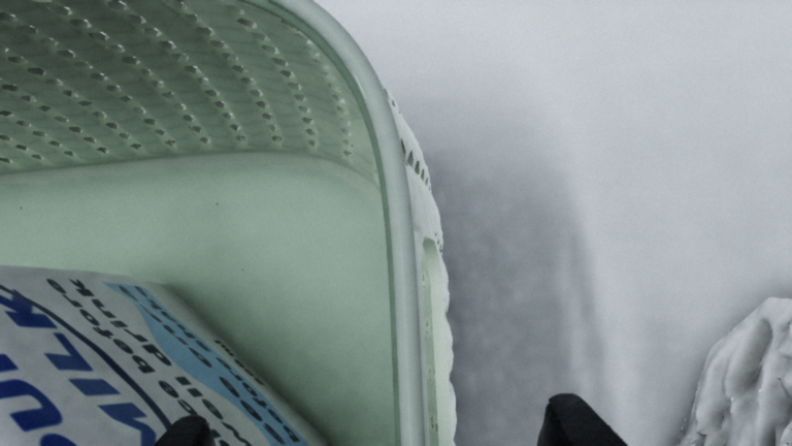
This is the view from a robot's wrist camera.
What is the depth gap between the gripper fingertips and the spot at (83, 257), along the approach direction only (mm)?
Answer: 112
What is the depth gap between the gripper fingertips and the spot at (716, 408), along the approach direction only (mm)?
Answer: 55
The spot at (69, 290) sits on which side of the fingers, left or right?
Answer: left
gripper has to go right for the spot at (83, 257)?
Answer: no
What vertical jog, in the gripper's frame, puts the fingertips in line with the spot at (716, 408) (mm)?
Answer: 24 down
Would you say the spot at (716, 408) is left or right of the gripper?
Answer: right
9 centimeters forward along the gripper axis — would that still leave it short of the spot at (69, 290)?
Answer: no
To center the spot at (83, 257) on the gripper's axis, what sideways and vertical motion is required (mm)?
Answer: 74 left and 11 down
